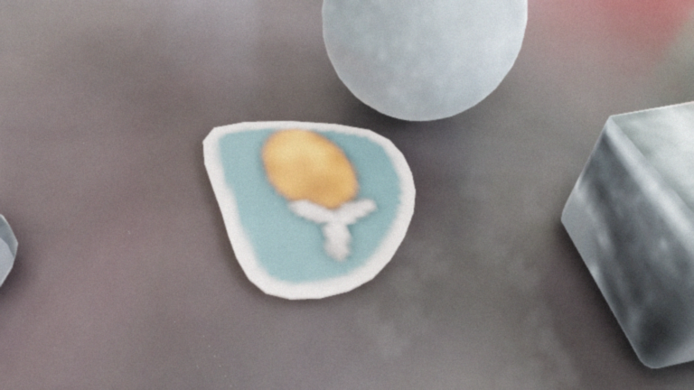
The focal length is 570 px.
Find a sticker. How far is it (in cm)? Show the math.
Pixel: (320, 218)
Edges: (221, 212), (413, 206)
Size in pixels = sqrt((413 - 221)^2 + (212 - 206)^2) = 192 px
Actual size: about 4.7 cm
Depth = focal length * actual size / size in pixels = 570 * 4.7 / 192 = 14.0 cm
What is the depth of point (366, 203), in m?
0.14
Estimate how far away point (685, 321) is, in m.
0.10
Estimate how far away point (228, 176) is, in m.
0.15
